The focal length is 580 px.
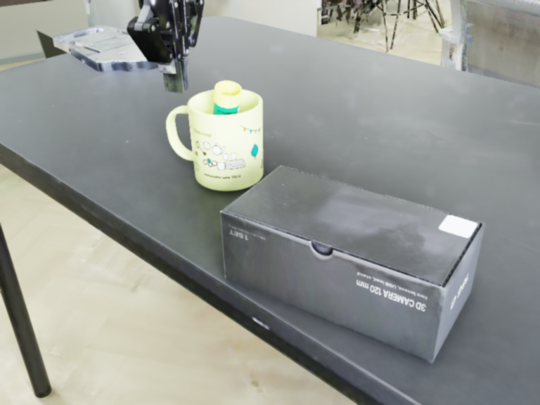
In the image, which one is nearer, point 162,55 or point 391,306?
point 391,306

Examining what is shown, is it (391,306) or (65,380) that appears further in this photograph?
(65,380)

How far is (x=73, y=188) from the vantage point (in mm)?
701

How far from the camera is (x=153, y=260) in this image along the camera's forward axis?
67.1 cm

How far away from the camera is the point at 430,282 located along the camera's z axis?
1.393 ft

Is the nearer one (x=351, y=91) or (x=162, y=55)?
(x=162, y=55)

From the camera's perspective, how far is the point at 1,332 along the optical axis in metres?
1.534

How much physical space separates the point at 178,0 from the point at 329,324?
38.2 centimetres

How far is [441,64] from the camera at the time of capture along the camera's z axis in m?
1.630

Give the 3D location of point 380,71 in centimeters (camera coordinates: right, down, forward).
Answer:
(19.6, -23.2, 103.6)

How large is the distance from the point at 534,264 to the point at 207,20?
101.3 cm

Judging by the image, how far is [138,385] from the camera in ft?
4.517

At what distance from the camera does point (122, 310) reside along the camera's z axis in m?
1.601

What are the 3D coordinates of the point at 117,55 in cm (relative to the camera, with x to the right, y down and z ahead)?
(-28.2, -27.3, 108.2)

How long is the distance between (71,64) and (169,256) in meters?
0.651

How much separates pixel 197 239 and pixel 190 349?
3.071ft

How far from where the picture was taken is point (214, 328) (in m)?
1.534
